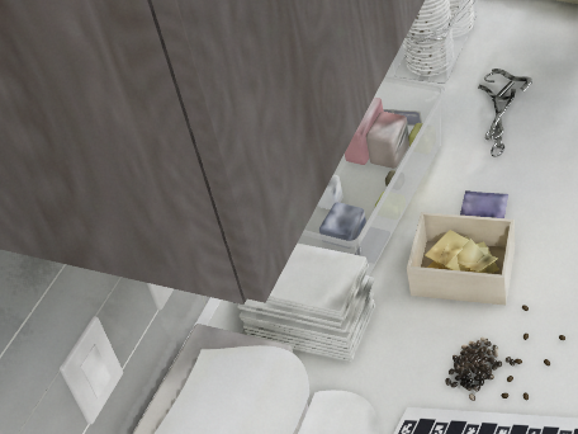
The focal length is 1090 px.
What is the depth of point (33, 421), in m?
1.184
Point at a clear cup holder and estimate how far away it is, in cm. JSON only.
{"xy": [423, 62], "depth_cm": 194.8}
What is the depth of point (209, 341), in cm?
142.0
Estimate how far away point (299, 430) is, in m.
1.459
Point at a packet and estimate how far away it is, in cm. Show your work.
Position in the image: (387, 149)
Edges: (382, 166), (393, 112)
Size in pixels = sqrt((393 - 382)^2 + (166 - 112)^2) = 55 px
Real size: about 9.0 cm
Distance = focal length * real size / size in pixels = 1090 * 9.0 / 55 = 178.4 cm
